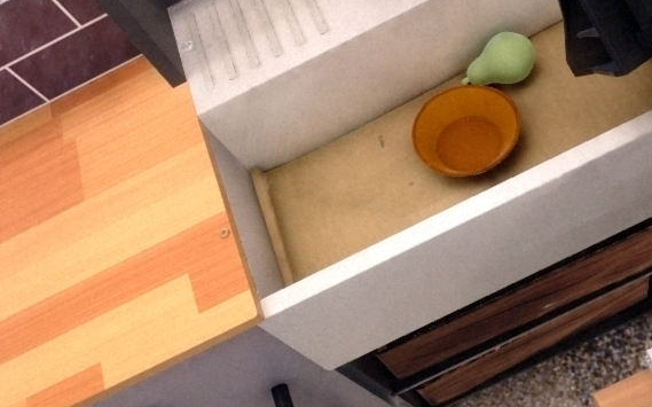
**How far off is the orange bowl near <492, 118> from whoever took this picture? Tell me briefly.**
Roughly 528mm.

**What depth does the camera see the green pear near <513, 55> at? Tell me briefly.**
Maybe 508mm.

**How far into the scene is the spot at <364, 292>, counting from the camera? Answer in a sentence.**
The camera is 457mm from the spot at <364, 292>.

